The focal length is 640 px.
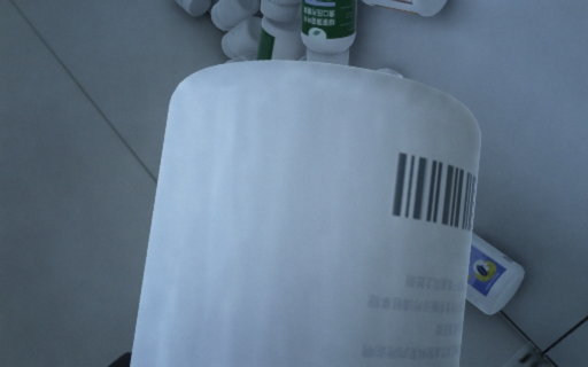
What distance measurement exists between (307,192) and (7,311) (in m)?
0.446

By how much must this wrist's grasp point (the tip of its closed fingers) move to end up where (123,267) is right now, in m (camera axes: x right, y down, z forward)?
(-0.135, 0.033, 0.399)

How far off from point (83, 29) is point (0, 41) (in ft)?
0.277

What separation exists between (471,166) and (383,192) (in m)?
0.018

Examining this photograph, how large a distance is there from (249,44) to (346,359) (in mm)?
614

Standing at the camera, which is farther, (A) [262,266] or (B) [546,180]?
(B) [546,180]

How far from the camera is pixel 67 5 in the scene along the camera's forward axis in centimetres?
69.8

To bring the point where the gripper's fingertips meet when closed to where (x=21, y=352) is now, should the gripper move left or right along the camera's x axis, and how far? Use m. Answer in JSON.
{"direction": "left", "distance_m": 0.190}

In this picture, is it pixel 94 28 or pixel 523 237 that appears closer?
pixel 523 237

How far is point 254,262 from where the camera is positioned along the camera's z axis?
0.078 meters

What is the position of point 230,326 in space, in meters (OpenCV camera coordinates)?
(-0.008, 0.017, 0.078)

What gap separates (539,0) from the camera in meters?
0.445

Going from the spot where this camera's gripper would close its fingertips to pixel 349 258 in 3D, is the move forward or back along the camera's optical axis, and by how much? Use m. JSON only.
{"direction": "back", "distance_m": 0.032}

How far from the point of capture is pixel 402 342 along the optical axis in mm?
79

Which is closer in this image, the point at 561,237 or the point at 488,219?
the point at 561,237

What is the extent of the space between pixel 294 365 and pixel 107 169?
1.707ft

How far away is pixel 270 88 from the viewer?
3.16 inches

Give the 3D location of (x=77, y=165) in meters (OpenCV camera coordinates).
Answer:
(-0.191, -0.016, 0.561)

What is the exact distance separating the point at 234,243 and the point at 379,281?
18mm

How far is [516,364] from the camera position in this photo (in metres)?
0.544

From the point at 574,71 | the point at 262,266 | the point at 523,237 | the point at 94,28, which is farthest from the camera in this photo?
the point at 94,28

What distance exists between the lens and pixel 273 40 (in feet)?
1.979

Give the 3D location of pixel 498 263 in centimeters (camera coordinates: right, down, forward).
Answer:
(16.8, 6.5, 52.1)

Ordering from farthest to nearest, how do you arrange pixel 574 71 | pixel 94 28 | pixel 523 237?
1. pixel 94 28
2. pixel 523 237
3. pixel 574 71

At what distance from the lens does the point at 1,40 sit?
63.7 cm

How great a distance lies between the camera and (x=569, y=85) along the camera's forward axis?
0.451 metres

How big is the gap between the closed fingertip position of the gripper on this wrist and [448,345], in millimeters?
35
